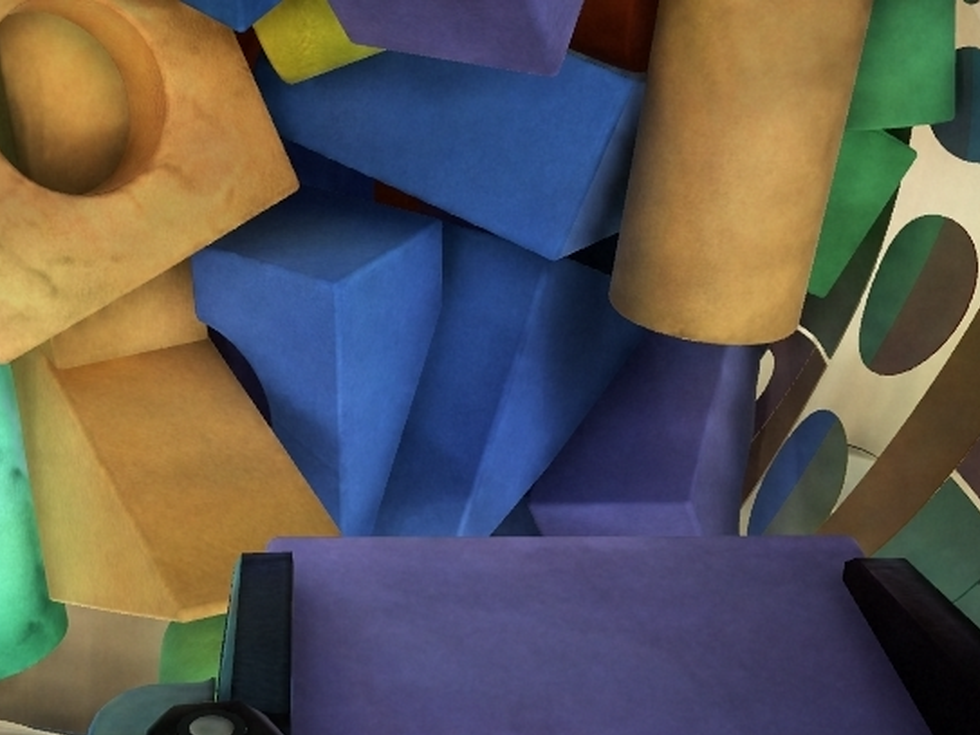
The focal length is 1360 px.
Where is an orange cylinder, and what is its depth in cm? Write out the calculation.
Pixel: (719, 150)
Endpoints: (635, 145), (831, 179)
Apparent size = √((831 - 635)² + (179 - 145)²) = 199 px
Physical size ≈ 3.7 cm
Depth = focal length × physical size / apparent size = 1360 × 3.7 / 199 = 25.3 cm
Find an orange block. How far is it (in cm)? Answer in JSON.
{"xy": [118, 511], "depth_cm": 24.5}
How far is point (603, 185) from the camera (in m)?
0.275
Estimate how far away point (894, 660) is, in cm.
14.8
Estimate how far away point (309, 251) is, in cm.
27.0
